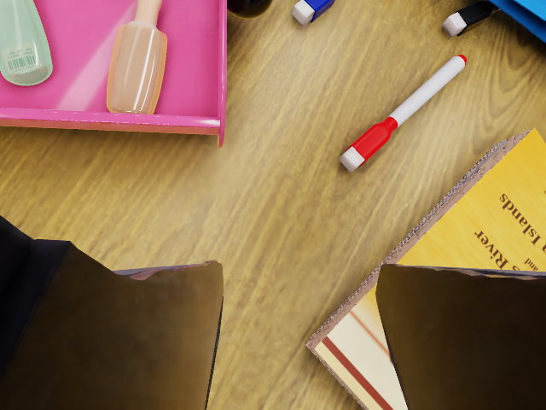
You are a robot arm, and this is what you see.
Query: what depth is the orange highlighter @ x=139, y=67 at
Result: 8.8in
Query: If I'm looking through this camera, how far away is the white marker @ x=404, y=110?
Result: 10.4in
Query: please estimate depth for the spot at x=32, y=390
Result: 1.1in
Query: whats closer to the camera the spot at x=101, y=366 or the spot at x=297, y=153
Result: the spot at x=101, y=366
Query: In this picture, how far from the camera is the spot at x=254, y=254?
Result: 9.5in
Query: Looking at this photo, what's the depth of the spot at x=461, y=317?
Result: 2.6in
